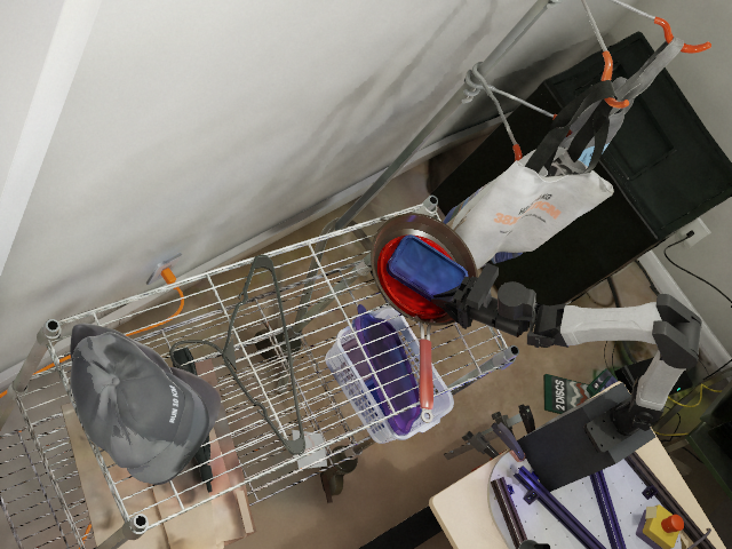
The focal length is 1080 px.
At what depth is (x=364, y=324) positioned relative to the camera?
2395 millimetres

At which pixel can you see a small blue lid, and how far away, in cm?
(413, 260), 228.0 cm

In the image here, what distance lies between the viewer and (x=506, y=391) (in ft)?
11.50

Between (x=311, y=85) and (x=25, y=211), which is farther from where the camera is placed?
(x=311, y=85)

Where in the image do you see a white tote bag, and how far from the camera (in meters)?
(523, 191), 2.259 meters

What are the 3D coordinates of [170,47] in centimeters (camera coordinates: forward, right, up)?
(163.7, -29.6, 34.4)

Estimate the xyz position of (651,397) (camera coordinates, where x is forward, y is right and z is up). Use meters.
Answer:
(2.195, 0.580, -0.250)

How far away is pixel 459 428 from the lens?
337.2 centimetres

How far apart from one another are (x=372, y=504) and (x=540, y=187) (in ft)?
4.11

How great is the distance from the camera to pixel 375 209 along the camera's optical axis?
11.757ft

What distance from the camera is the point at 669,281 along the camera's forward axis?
12.927ft

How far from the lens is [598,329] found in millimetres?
2048

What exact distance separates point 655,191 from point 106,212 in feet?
5.61

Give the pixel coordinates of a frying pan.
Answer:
[447, 240]

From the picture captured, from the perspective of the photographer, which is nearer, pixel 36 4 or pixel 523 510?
pixel 36 4

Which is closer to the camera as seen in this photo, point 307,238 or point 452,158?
point 307,238

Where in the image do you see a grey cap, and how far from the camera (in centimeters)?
(145,403), 179.8 centimeters

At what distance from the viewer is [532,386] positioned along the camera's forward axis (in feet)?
11.68

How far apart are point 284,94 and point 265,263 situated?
35.3 cm

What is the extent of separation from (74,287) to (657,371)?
1.32m

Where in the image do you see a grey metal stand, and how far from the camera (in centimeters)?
[480, 71], 244.8 centimeters

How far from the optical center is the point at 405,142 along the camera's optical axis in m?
3.41
